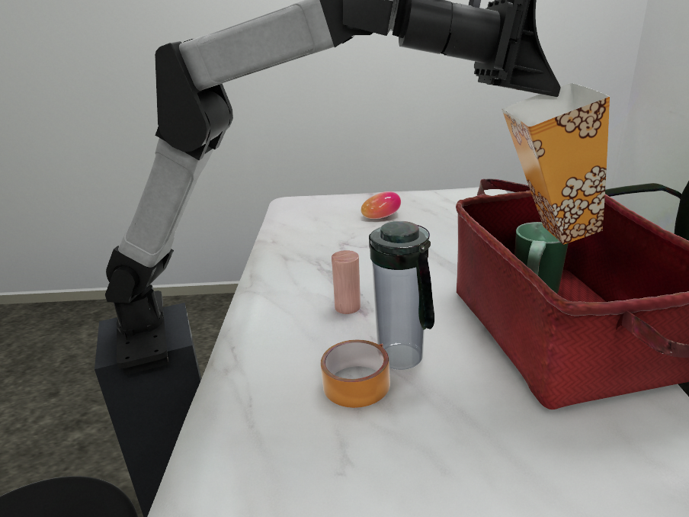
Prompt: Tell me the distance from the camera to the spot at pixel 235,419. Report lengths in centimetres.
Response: 67.8 cm

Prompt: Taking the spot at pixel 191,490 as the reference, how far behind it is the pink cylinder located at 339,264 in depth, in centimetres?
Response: 25.2 cm

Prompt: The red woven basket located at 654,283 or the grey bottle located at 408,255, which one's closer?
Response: the grey bottle

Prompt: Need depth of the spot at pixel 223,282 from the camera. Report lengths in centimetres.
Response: 239.5 cm

